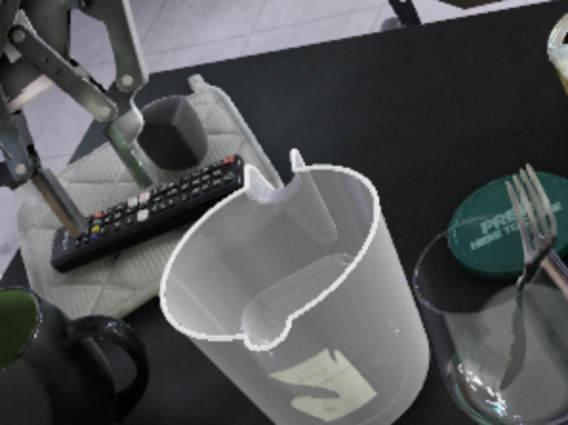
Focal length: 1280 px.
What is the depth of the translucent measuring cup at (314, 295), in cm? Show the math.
Real size ~ 15.8 cm
Edge pixels: (219, 204), (417, 393)
Size in pixels = sqrt((417 - 219)**2 + (393 - 204)**2) = 274 px
Depth = focal length * real size / size in pixels = 1280 * 15.8 / 274 = 73.8 cm
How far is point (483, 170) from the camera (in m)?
0.87
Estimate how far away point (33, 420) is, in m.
0.78
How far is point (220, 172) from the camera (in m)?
0.95
